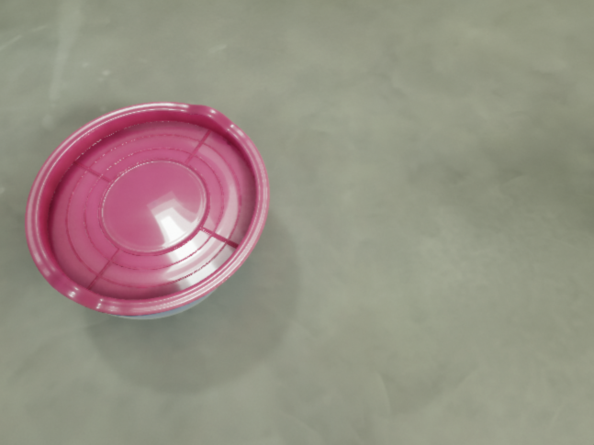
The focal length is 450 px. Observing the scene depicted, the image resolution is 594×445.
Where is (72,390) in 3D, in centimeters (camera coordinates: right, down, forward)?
(-17.5, 13.0, 35.7)

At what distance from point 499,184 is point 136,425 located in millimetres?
385

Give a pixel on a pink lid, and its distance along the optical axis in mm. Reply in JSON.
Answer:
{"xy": [116, 206], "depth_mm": 343}

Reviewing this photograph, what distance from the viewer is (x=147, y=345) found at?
0.372 metres

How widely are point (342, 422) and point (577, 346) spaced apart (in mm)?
203

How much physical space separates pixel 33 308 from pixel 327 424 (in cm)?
25.9

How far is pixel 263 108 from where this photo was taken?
47.9cm

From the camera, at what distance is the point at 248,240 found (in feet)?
1.043

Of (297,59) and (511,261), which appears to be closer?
(511,261)

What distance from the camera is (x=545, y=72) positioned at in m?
0.511

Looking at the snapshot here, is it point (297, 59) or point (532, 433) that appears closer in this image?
point (532, 433)

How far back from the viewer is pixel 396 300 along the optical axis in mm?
394

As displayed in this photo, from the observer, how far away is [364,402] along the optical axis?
36.0 centimetres

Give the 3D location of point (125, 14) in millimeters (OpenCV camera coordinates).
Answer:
(-210, -256, 535)

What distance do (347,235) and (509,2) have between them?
0.392m

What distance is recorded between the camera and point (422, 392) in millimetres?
364

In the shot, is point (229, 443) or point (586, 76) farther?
point (586, 76)

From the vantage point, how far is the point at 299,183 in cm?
44.1
